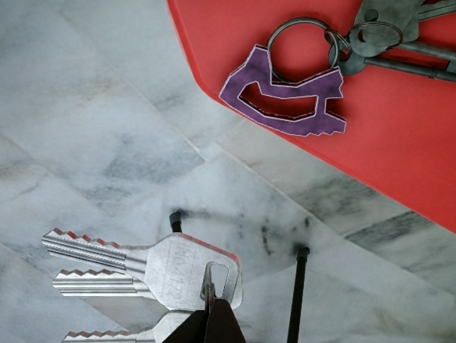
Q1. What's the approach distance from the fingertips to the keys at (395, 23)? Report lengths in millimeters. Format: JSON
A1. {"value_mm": 96}

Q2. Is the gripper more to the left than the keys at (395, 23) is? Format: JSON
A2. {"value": true}

